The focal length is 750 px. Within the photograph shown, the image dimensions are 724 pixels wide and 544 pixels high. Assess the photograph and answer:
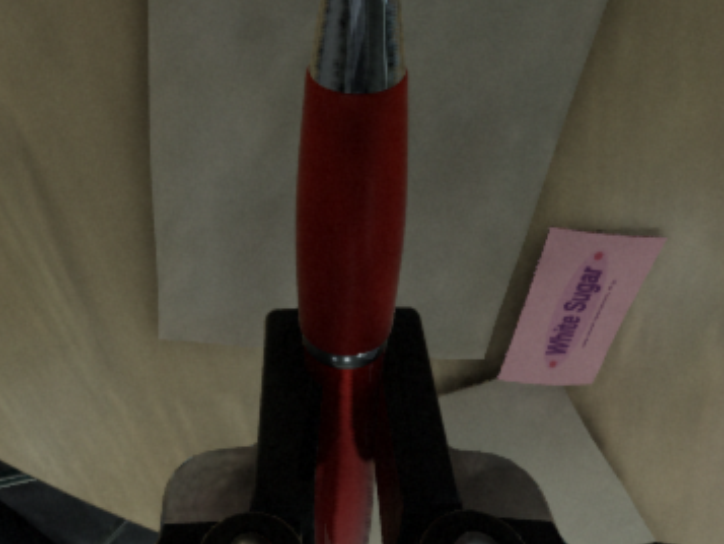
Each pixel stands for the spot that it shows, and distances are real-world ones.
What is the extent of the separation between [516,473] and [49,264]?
17.0 centimetres

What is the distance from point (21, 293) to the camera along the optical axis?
0.23 metres

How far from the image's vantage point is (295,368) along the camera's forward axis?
0.345 feet

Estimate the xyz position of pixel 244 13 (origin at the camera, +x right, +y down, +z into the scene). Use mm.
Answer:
(-28, -61, 174)

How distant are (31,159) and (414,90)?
0.10 metres

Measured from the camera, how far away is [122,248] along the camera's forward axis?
0.22 metres

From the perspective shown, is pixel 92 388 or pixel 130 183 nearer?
pixel 130 183

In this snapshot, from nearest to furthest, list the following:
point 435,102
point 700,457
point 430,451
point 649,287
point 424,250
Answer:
point 430,451
point 435,102
point 424,250
point 649,287
point 700,457

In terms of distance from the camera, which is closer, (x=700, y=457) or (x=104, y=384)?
(x=104, y=384)

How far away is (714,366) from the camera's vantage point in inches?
10.52

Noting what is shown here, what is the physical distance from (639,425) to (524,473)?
8.16 inches

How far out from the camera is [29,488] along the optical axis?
1.46 metres

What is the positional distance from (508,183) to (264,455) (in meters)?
0.13

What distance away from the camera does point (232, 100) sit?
0.19 metres

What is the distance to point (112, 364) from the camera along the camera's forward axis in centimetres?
24.8

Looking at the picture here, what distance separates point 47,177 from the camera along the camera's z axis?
0.20 m

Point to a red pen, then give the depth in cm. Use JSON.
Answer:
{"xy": [368, 171], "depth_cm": 7.8}

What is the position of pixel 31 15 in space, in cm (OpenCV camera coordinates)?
(-7.9, -6.1, 17.2)
